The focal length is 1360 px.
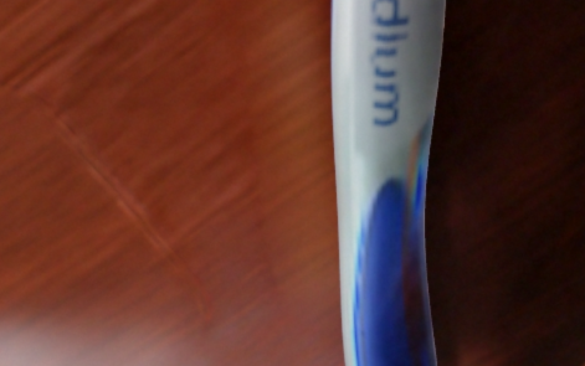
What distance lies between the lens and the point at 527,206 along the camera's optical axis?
225 millimetres

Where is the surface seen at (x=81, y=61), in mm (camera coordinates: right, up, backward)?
(-33, 19, -212)

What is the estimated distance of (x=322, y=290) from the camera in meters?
0.234

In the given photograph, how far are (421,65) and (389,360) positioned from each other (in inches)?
1.73

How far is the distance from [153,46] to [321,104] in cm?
2.8

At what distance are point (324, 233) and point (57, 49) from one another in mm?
54

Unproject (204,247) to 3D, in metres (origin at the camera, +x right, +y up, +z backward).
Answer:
(-0.015, -0.011, -0.229)

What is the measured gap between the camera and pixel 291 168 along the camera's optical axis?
221 mm

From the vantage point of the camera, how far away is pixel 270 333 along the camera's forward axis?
0.781 ft

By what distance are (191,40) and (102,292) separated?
0.164 ft

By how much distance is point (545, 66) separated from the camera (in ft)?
0.697

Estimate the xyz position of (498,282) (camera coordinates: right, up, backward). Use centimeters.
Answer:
(3.6, -1.7, -23.3)

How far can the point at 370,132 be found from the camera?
0.173 metres

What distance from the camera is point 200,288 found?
0.765 ft

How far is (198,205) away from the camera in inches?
8.85

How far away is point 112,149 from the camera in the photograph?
219 millimetres

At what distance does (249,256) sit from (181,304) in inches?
0.60

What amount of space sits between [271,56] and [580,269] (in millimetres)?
67
